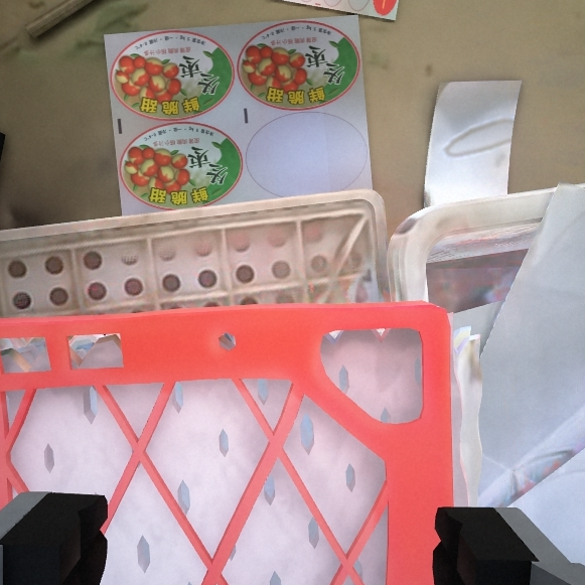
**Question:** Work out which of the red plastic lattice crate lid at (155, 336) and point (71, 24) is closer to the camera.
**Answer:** The red plastic lattice crate lid at (155, 336).

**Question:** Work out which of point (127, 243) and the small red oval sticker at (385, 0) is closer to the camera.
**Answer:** Point (127, 243).

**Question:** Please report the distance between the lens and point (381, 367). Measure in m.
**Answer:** 0.151 m.

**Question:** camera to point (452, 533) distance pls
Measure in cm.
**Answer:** 7.6 cm.

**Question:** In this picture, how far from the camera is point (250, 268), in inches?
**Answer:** 12.8 in.

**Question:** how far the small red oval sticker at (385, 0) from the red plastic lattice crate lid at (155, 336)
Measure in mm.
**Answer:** 622 mm.

